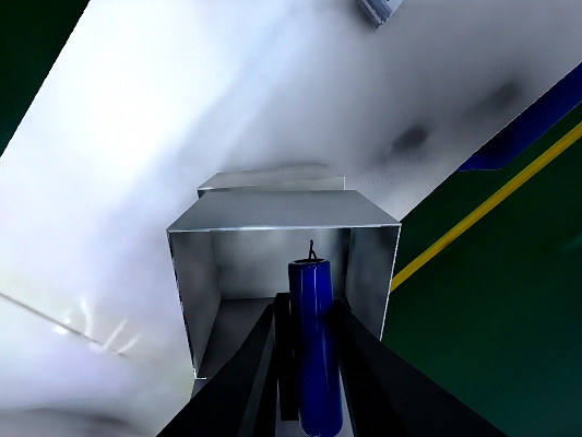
Operator: Identify whichever of the spot at pixel (x=170, y=272) and the grey-white carton at pixel (x=308, y=177) lies farther from the camera.
Robot: the spot at pixel (x=170, y=272)
Operator: How far does the spot at pixel (x=315, y=248) lie from the point of view of this shot?
Robot: ~18.0cm
Operator: Looking from the camera, how much further away is the spot at pixel (x=2, y=430) than the spot at pixel (x=358, y=358)?
Robot: ~25.4cm
Operator: Between the spot at pixel (x=567, y=222) and the spot at pixel (x=225, y=247), which is at greater depth?
Robot: the spot at pixel (x=567, y=222)
Operator: What depth does the camera see the spot at pixel (x=227, y=51) at?
Robot: ~19.1cm
Operator: How far apart, point to point, are the grey-white carton at pixel (x=308, y=177) and the spot at pixel (x=2, y=430)?
Robot: ~52.1cm
